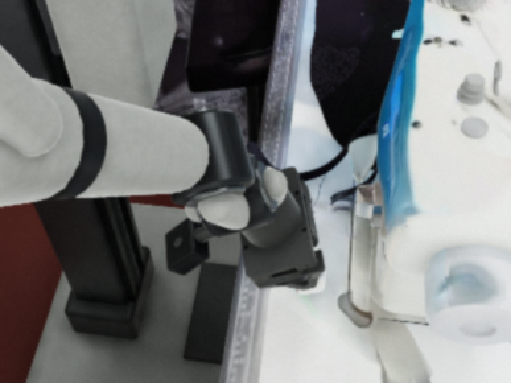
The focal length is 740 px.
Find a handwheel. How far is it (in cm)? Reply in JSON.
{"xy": [490, 307], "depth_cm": 54.4}
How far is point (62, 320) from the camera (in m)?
1.417
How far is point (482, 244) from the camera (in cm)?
57.5
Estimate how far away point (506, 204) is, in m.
0.579
